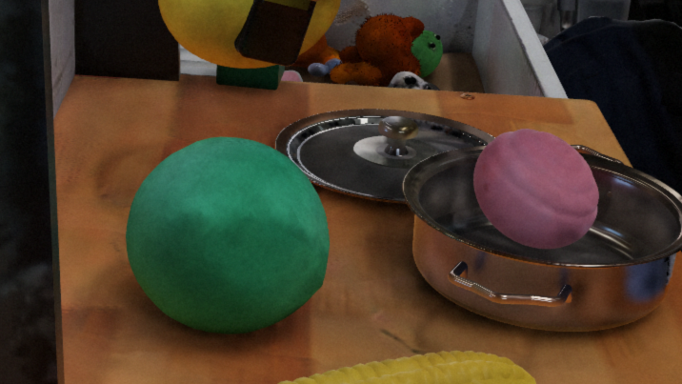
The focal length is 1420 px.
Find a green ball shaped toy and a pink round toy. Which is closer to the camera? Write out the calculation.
Green ball shaped toy: at (225, 201), depth ≈ 41.5 cm
Pink round toy: at (517, 185), depth ≈ 47.0 cm
Depths: 41.5 < 47.0
Closer to the camera: green ball shaped toy
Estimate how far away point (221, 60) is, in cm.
50.7
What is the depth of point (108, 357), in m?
0.427
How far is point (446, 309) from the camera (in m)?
0.469
